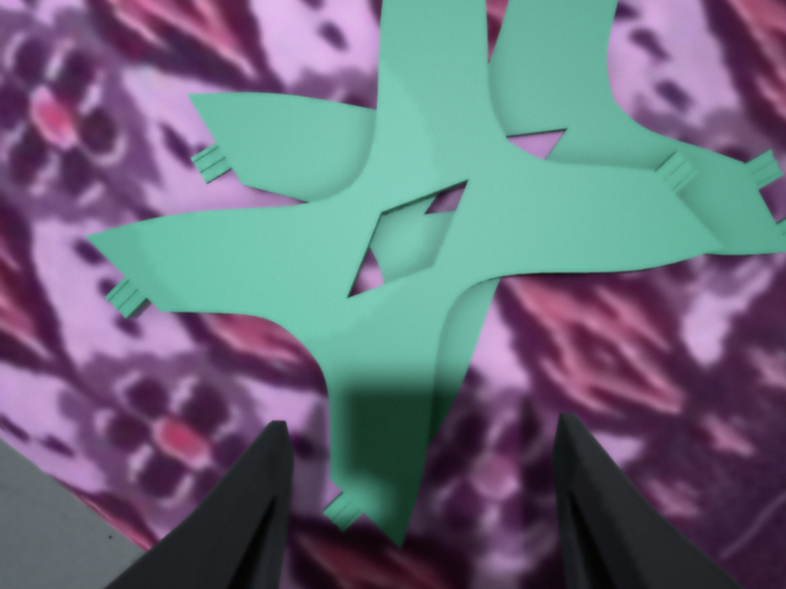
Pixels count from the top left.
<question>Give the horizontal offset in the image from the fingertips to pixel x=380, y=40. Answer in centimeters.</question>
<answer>Left: 1.2 cm</answer>
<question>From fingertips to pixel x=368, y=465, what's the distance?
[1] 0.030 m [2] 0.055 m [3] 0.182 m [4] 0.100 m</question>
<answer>[2]</answer>
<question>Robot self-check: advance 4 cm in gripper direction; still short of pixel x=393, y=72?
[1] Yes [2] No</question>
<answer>[1]</answer>
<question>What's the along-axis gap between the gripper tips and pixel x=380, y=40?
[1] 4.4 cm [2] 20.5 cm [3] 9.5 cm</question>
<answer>[3]</answer>
